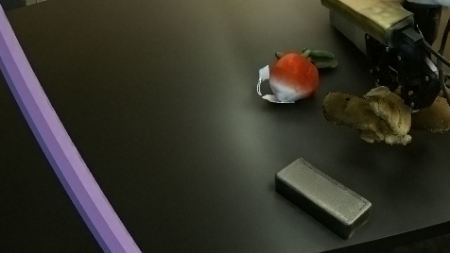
- How wide is the dark grey whiteboard eraser near (325, 201) where the fingers would close on it? Use inches. Tell me briefly.
- Something like 2.2 inches.
- length the dark grey whiteboard eraser near (325, 201) please
Use inches. Tell me briefly.
- It measures roughly 5.1 inches.
- i need the depth for the dark grey whiteboard eraser near (325, 201)
Use inches. Tell me briefly.
- Roughly 20.7 inches.
